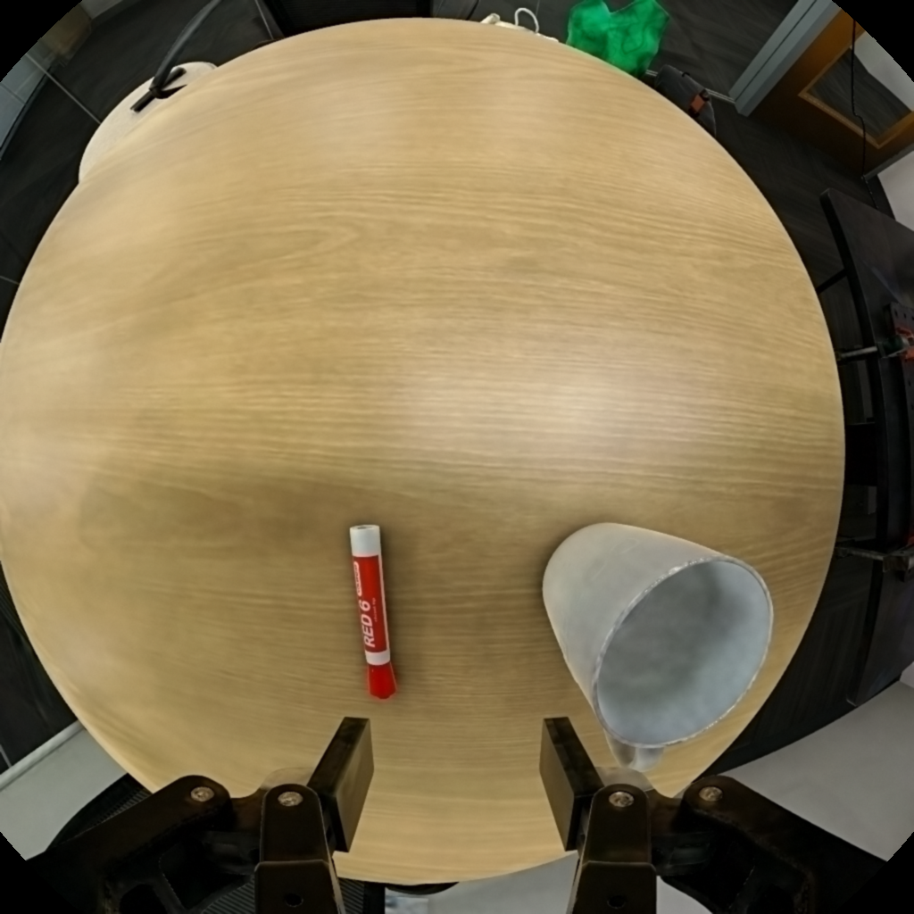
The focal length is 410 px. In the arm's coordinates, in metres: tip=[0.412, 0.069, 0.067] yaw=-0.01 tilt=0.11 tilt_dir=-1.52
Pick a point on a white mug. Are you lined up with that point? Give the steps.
White mug: at (658, 640)
Where the gripper would land: (455, 589)
Offset right in the image ≈ 0.121 m
Offset up in the image ≈ -0.025 m
Image right, in the arm's axes = (cos(yaw), sin(yaw)) = (cos(-0.01), sin(-0.01)) = (1.000, -0.010)
Image up, in the arm's axes = (-sin(yaw), cos(yaw)) = (0.010, 1.000)
Move = offset right × image right + offset up × image up = 0.121 × (1.000, -0.010) + (-0.025) × (0.010, 1.000) = (0.121, -0.026) m
Goal = tip + move = (0.412, 0.069) + (0.121, -0.026) = (0.533, 0.043) m
Length of the move = √(0.121² + (-0.026)²) = 0.124 m
Lined up (within 0.02 m)? 0.124 ≥ 0.02, so no
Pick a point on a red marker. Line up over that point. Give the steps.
Red marker: at (367, 537)
Where the gripper would land: (455, 589)
Offset right in the image ≈ -0.052 m
Offset up in the image ≈ 0.037 m
Image right, in the arm's axes = (cos(yaw), sin(yaw)) = (cos(-0.01), sin(-0.01)) = (1.000, -0.010)
Image up, in the arm's axes = (-sin(yaw), cos(yaw)) = (0.010, 1.000)
Move = offset right × image right + offset up × image up = -0.052 × (1.000, -0.010) + 0.037 × (0.010, 1.000) = (-0.052, 0.038) m
Goal = tip + move = (0.412, 0.069) + (-0.052, 0.038) = (0.360, 0.107) m
Length of the move = √((-0.052)² + 0.038²) = 0.064 m
Lined up before moving (within 0.02 m)? 0.064 ≥ 0.02, so no
